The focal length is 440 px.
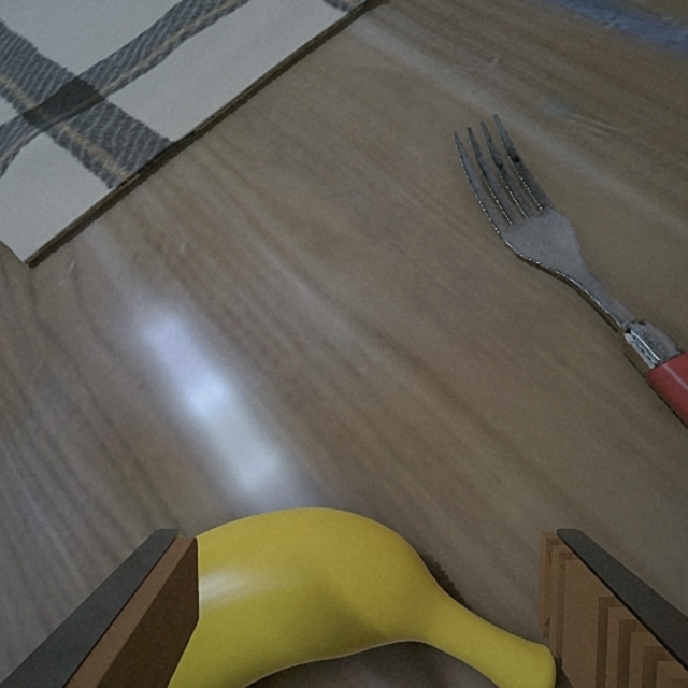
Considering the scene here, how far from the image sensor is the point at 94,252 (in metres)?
0.20

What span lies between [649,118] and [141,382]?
9.08 inches

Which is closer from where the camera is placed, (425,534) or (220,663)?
(220,663)

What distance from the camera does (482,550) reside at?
0.413ft

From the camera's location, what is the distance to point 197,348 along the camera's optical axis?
0.553 feet

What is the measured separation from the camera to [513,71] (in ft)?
0.68

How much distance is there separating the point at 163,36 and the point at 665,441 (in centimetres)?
31.1

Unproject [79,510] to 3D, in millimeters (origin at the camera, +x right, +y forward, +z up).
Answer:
(-89, 149, -56)

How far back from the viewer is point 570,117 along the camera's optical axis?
19.0 centimetres

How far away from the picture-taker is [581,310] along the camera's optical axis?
0.15 metres

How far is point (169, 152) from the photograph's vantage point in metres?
0.22

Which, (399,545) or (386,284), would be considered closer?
(399,545)

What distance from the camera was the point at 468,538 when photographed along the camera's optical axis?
12.8 cm

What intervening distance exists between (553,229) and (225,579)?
15.7 cm

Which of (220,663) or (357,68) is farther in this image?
(357,68)

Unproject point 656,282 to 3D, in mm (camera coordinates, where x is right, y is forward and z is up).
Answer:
(108, 152, 21)

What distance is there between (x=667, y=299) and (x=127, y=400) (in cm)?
19.4
